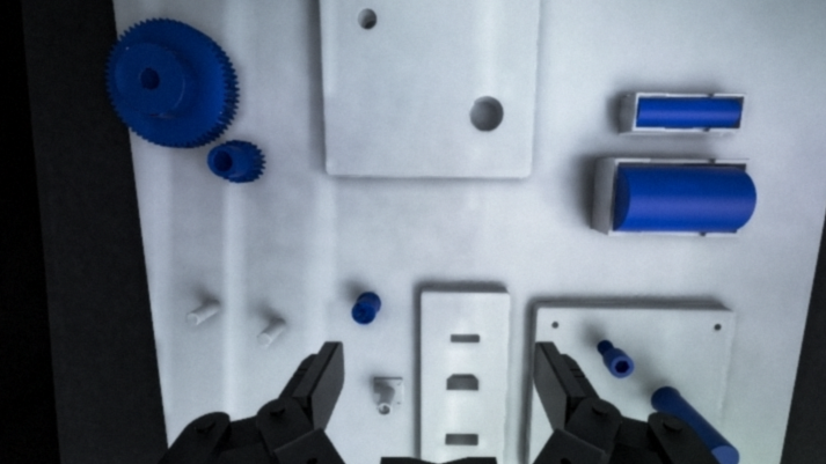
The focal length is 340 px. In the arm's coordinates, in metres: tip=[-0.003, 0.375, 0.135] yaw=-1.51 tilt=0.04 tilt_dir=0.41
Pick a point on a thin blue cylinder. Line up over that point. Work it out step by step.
Thin blue cylinder: pixel (713, 111)
Going straight down, the gripper lands at: (439, 319)
Offset right in the picture ≈ 0.133 m
Offset up in the picture ≈ 0.112 m
Picture right, in the arm's axes = (cos(yaw), sin(yaw)) = (cos(-1.51), sin(-1.51)) = (0.061, -0.998)
Picture up, in the arm's axes = (-sin(yaw), cos(yaw)) = (0.998, 0.061)
Move = offset right × picture right + offset up × picture up = 0.133 × (0.061, -0.998) + 0.112 × (0.998, 0.061) = (0.120, -0.126) m
Goal = tip + move = (-0.003, 0.375) + (0.120, -0.126) = (0.117, 0.249) m
Distance to move = √(0.120² + (-0.126)²) = 0.174 m
Lined up already (within 0.02 m)? 0.174 ≥ 0.02, so no
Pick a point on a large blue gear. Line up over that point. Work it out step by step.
Large blue gear: pixel (165, 83)
Going straight down, the gripper lands at: (439, 319)
Offset right in the picture ≈ -0.132 m
Offset up in the picture ≈ 0.123 m
Picture right, in the arm's axes = (cos(yaw), sin(yaw)) = (cos(-1.51), sin(-1.51)) = (0.061, -0.998)
Picture up, in the arm's axes = (-sin(yaw), cos(yaw)) = (0.998, 0.061)
Move = offset right × picture right + offset up × picture up = -0.132 × (0.061, -0.998) + 0.123 × (0.998, 0.061) = (0.115, 0.139) m
Goal = tip + move = (-0.003, 0.375) + (0.115, 0.139) = (0.112, 0.514) m
Distance to move = √(0.115² + 0.139²) = 0.180 m
Lined up already (within 0.02 m)? 0.180 ≥ 0.02, so no
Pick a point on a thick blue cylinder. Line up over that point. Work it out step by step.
Thick blue cylinder: pixel (643, 197)
Going straight down, the gripper lands at: (439, 319)
Offset right in the picture ≈ 0.094 m
Offset up in the picture ≈ 0.071 m
Picture right, in the arm's axes = (cos(yaw), sin(yaw)) = (cos(-1.51), sin(-1.51)) = (0.061, -0.998)
Picture up, in the arm's axes = (-sin(yaw), cos(yaw)) = (0.998, 0.061)
Move = offset right × picture right + offset up × picture up = 0.094 × (0.061, -0.998) + 0.071 × (0.998, 0.061) = (0.077, -0.089) m
Goal = tip + move = (-0.003, 0.375) + (0.077, -0.089) = (0.074, 0.286) m
Distance to move = √(0.077² + (-0.089)²) = 0.118 m
Lined up already (within 0.02 m)? 0.118 ≥ 0.02, so no
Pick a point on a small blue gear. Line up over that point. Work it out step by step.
Small blue gear: pixel (224, 156)
Going straight down, the gripper lands at: (439, 319)
Offset right in the picture ≈ -0.111 m
Offset up in the picture ≈ 0.090 m
Picture right, in the arm's axes = (cos(yaw), sin(yaw)) = (cos(-1.51), sin(-1.51)) = (0.061, -0.998)
Picture up, in the arm's axes = (-sin(yaw), cos(yaw)) = (0.998, 0.061)
Move = offset right × picture right + offset up × picture up = -0.111 × (0.061, -0.998) + 0.090 × (0.998, 0.061) = (0.083, 0.116) m
Goal = tip + move = (-0.003, 0.375) + (0.083, 0.116) = (0.080, 0.491) m
Distance to move = √(0.083² + 0.116²) = 0.143 m
Lined up already (within 0.02 m)? 0.143 ≥ 0.02, so no
